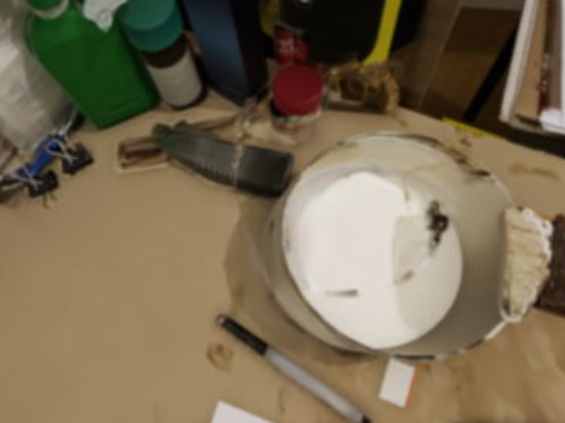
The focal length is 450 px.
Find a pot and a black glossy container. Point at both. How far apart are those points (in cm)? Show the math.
Pot: at (408, 205), depth ≈ 34.9 cm
Black glossy container: at (330, 14), depth ≈ 30.6 cm
Difference in the image plane ≈ 14.7 cm
Depth difference = 34.9 - 30.6 = 4.3 cm
Total distance = sqrt(difference in the image plane^2 + depth difference^2) = sqrt(14.7^2 + 4.3^2) = 15.3 cm
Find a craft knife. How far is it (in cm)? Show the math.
Location: (246, 168)
Edge pixels: (120, 146), (289, 174)
Apparent size = sqrt((289 - 120)^2 + (174 - 146)^2) = 171 px
Real size ≈ 15.7 cm
Distance = focal length * real size / apparent size = 450 * 15.7 / 171 = 41.3 cm
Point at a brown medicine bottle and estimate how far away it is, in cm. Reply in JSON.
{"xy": [159, 6], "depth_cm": 32.1}
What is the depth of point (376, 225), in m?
0.347
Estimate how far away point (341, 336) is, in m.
0.269
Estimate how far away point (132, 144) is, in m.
0.407
